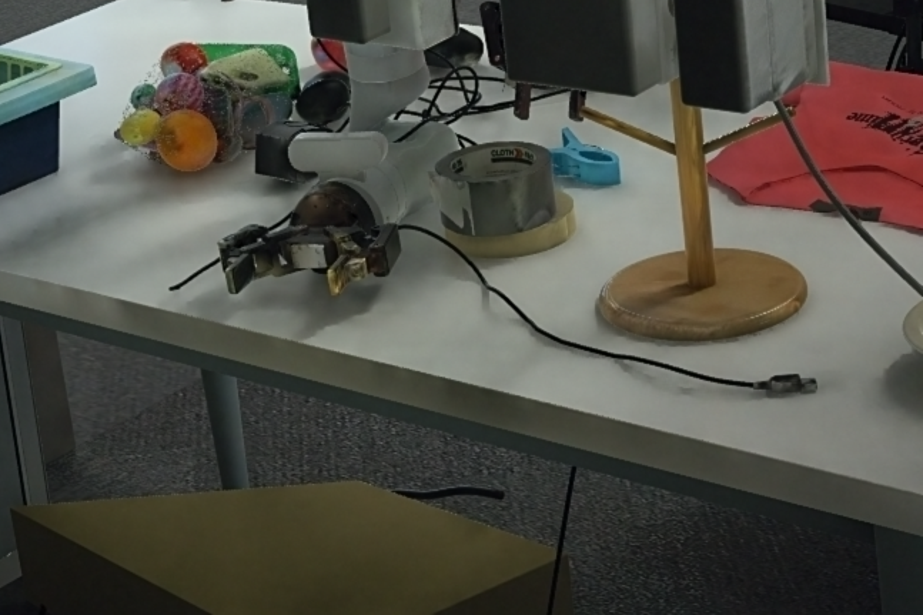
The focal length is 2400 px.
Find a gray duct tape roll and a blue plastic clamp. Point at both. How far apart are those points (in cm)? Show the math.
Gray duct tape roll: at (481, 186), depth ~ 205.2 cm
Blue plastic clamp: at (602, 166), depth ~ 220.9 cm
Difference in the image plane ~ 11.9 cm
Depth difference = 220.9 - 205.2 = 15.7 cm
Total distance = sqrt(difference in the image plane**2 + depth difference**2) = sqrt(11.9**2 + 15.7**2) = 19.7 cm
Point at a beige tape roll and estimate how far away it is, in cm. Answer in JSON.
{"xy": [562, 227], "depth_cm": 209.0}
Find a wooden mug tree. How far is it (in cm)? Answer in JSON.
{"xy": [629, 301], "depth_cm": 192.1}
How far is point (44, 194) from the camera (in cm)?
238.0
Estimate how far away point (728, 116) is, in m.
2.358
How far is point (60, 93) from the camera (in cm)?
238.4
